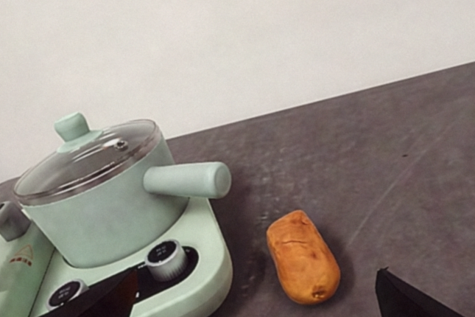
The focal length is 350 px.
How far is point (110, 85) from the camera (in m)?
0.78
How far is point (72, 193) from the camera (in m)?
0.30
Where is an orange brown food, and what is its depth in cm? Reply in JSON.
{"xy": [315, 284], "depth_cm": 26.5}
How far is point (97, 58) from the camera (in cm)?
75.3
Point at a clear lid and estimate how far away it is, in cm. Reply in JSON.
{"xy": [57, 170], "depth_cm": 31.8}
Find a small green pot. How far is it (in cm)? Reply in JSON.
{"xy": [157, 192], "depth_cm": 33.1}
